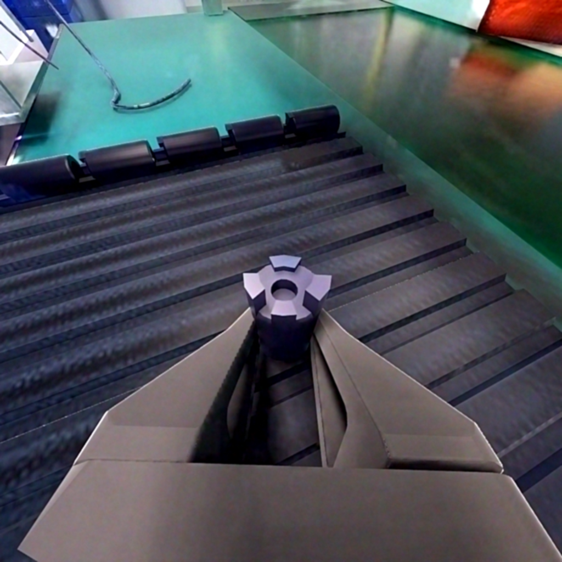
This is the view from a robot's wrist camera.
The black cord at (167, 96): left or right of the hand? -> Left.
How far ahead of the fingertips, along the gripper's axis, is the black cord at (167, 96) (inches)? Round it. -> Approximately 12 in.
